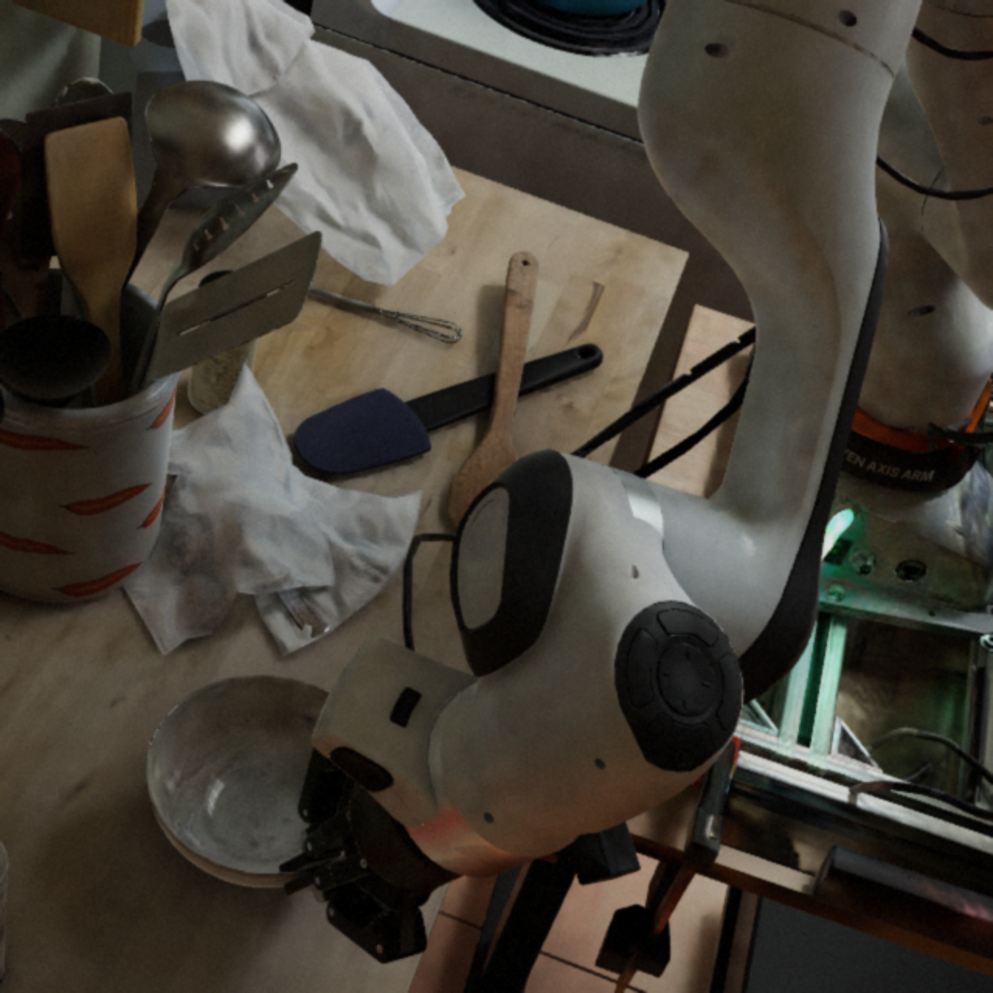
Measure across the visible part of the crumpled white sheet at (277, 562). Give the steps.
Real size ≈ 15.5 cm
Edge pixels: (172, 486), (350, 615)
Apparent size = sqrt((350 - 172)^2 + (615 - 486)^2) = 220 px
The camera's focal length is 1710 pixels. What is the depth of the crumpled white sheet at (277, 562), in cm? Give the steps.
Distance = focal length * real size / apparent size = 1710 * 15.5 / 220 = 120.5 cm
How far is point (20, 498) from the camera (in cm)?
106.8
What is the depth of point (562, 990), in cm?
205.7
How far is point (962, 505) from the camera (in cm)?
127.6
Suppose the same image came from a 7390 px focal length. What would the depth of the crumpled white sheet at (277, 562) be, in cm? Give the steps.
Distance = focal length * real size / apparent size = 7390 * 15.5 / 220 = 520.7 cm
